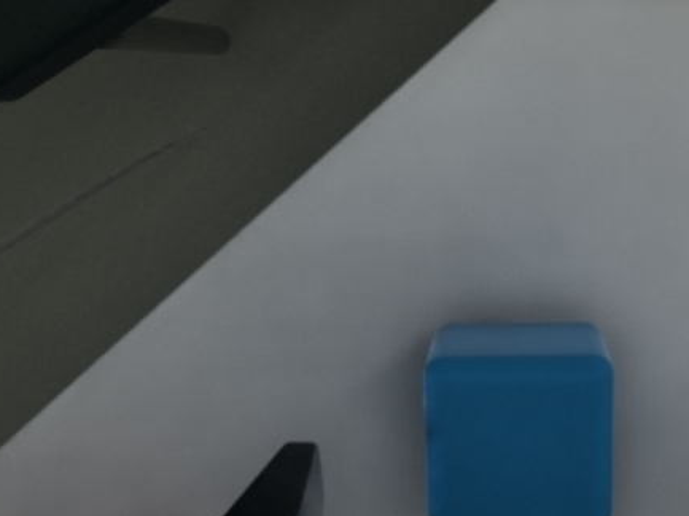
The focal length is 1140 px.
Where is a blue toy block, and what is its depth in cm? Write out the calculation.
Position in the image: (543, 405)
Endpoints: (425, 426), (613, 426)
Apparent span = 613 - 425 = 188 px
Real span ≈ 2.6 cm
Depth = focal length × real span / apparent span = 1140 × 2.6 / 188 = 15.8 cm
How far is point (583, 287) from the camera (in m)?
0.179
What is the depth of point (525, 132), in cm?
17.3
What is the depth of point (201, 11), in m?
0.877
